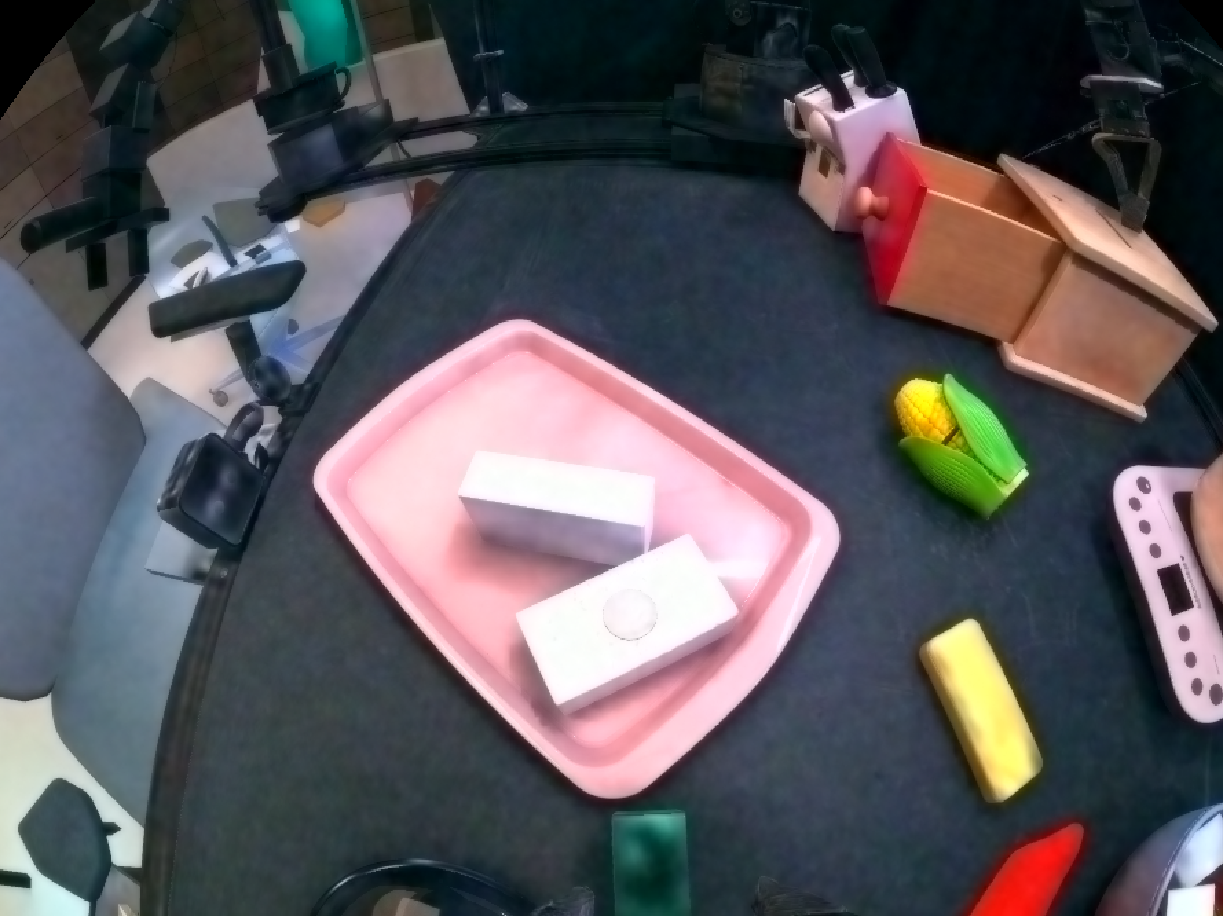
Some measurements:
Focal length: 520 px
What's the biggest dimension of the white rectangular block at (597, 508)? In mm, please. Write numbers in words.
Seventy-three millimetres
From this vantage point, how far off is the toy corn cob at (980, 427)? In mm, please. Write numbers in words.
One hundred ninety-six millimetres
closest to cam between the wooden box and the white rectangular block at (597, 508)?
The white rectangular block
